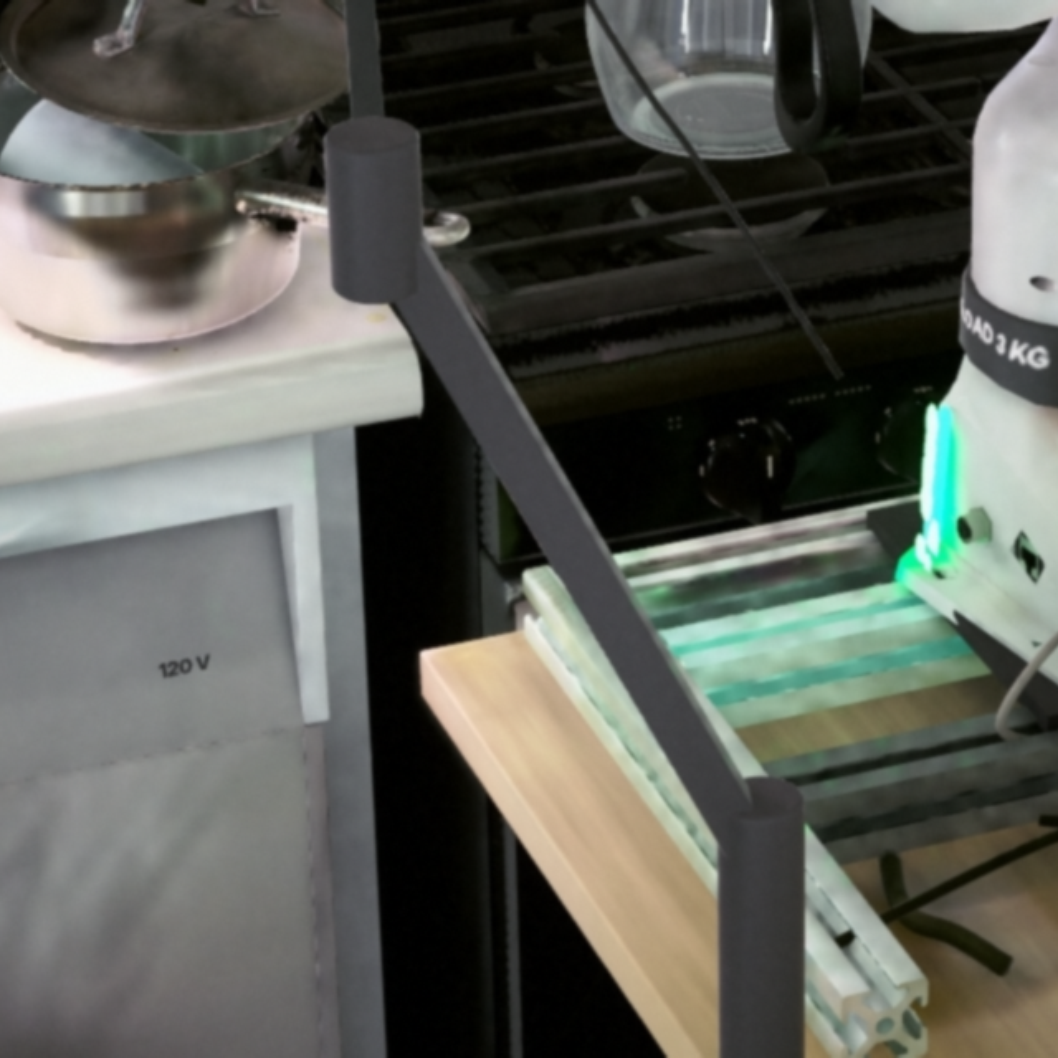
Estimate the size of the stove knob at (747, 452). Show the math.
True size ~ 5.3 cm
Opposite edges: (730, 512), (759, 413)
Size in the image = sqrt((759 - 730)**2 + (512 - 413)**2) = 103 px
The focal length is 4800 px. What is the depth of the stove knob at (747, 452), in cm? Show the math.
Distance = focal length * true size / size in the image = 4800 * 5.3 / 103 = 247.0 cm
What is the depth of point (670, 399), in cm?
240.9
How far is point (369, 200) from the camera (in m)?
1.685
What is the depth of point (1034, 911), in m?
2.052
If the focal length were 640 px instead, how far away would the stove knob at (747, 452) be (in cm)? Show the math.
Distance = focal length * true size / size in the image = 640 * 5.3 / 103 = 32.9 cm
